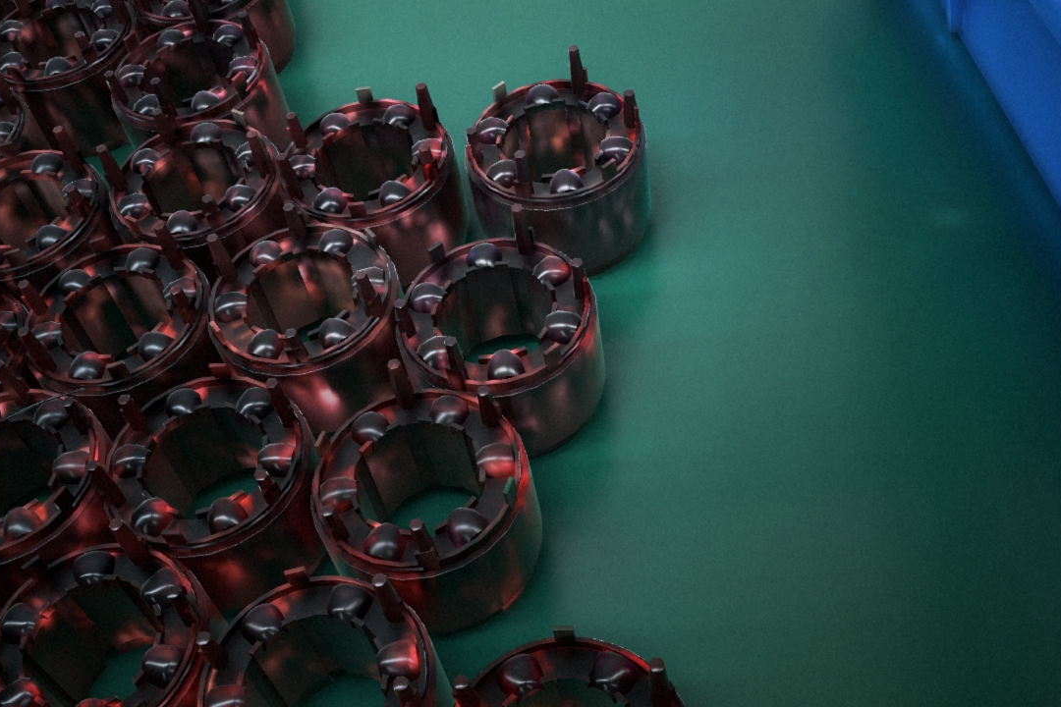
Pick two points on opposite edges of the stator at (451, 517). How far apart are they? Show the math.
Real span: about 5.5 cm
Edge pixels: (348, 419), (524, 586)
Apparent span = sqrt((524 - 348)^2 + (586 - 419)^2) = 243 px
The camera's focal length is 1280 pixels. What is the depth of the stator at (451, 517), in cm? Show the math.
Distance from the camera = focal length * real span / apparent span = 1280 * 5.5 / 243 = 29.0 cm
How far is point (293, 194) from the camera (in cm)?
33.9
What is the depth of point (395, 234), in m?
0.34
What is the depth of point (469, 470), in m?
0.30
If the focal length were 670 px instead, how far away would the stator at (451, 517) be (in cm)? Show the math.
Distance from the camera = focal length * real span / apparent span = 670 * 5.5 / 243 = 15.2 cm
